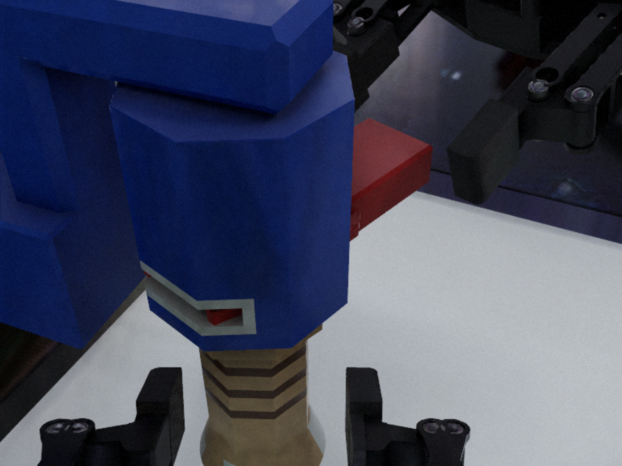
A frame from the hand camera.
From the wrist cam's viewpoint, getting the tool on the surface at (213,434) means going down.
Projected onto the approach axis, the distance from the fingertips to the surface at (393,329) comes to 216 millimetres.
With respect to the gripper tips, the lateral displacement of the surface at (393,329) is 58 millimetres right.
